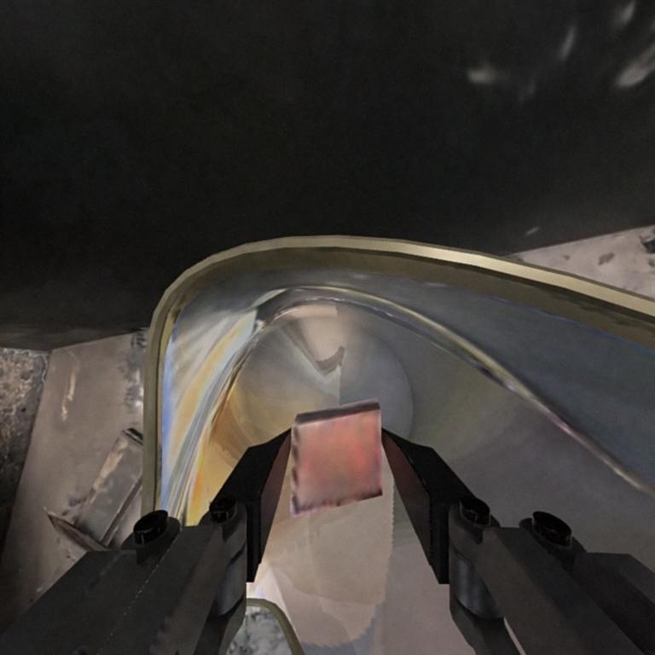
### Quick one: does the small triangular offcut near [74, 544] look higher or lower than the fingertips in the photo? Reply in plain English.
The small triangular offcut near [74, 544] is lower in the photo.

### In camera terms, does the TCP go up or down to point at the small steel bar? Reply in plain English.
Down from the camera's view.

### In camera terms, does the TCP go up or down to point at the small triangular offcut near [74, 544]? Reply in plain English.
Down from the camera's view.

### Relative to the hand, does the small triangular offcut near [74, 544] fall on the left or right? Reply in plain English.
Hmm, left.

